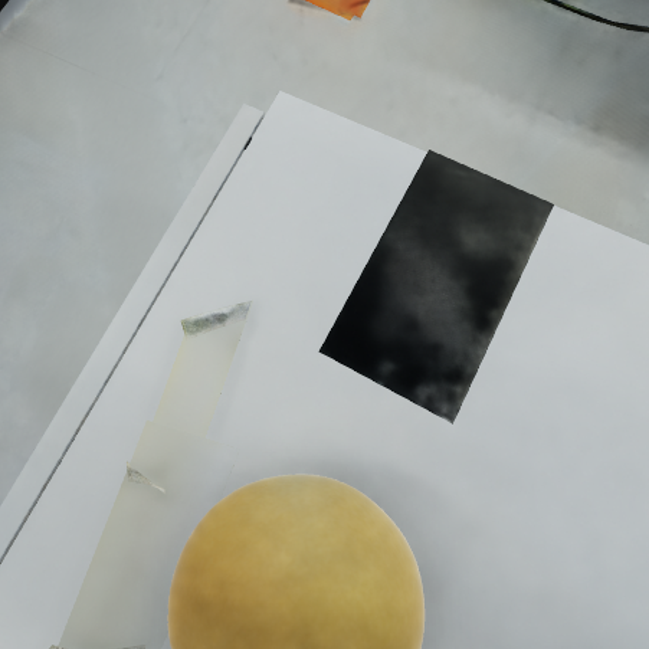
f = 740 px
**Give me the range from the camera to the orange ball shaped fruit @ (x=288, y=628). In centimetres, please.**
15.8 cm

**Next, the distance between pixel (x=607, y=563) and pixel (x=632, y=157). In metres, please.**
1.151 m

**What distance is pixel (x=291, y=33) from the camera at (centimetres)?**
128.5 cm

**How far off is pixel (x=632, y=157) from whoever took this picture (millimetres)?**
1241 mm

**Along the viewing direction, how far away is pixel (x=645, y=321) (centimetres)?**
25.3 cm

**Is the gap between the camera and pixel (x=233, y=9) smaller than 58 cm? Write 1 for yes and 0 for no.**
0

